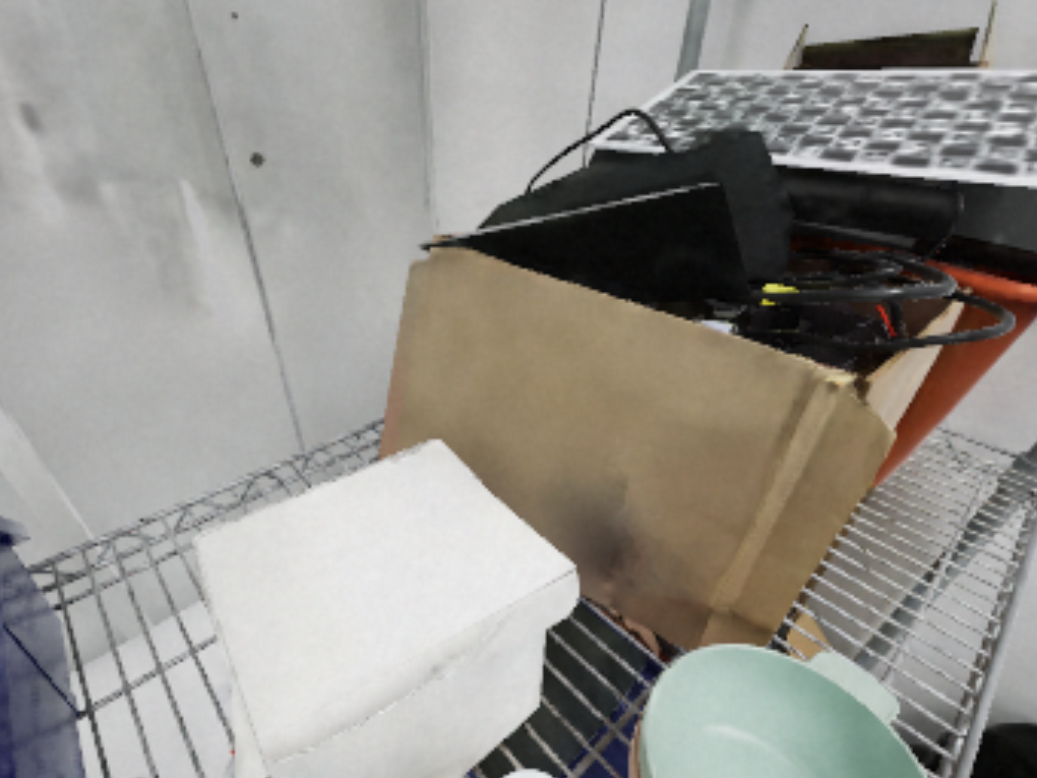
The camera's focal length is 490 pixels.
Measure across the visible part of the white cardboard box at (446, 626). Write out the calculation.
Physical span ≈ 14.9 cm
Edge pixels: (231, 712), (575, 575)
Span in pixels = sqrt((575 - 231)^2 + (712 - 575)^2) = 370 px
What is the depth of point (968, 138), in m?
0.309
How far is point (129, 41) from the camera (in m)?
0.703
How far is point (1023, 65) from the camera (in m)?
0.471
